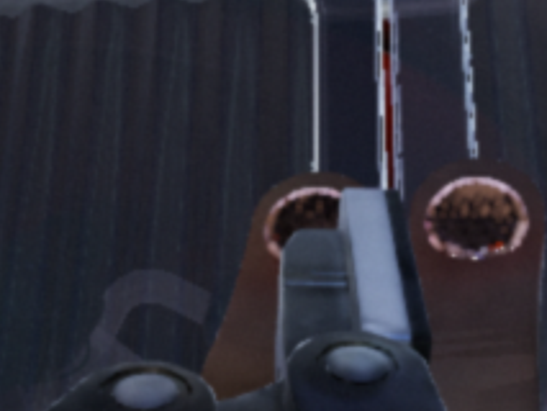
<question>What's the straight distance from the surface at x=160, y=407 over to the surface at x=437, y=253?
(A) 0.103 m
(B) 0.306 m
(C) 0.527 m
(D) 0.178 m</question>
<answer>(A)</answer>
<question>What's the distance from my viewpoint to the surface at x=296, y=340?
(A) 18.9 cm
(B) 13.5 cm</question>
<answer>(B)</answer>
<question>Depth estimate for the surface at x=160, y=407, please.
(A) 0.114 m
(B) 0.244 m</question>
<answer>(A)</answer>
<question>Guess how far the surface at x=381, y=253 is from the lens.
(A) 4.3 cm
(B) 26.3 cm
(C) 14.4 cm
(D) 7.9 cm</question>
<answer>(C)</answer>
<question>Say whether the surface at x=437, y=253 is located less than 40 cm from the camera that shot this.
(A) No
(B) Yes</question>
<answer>(B)</answer>
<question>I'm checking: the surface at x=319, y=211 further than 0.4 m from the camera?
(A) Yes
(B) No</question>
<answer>(B)</answer>
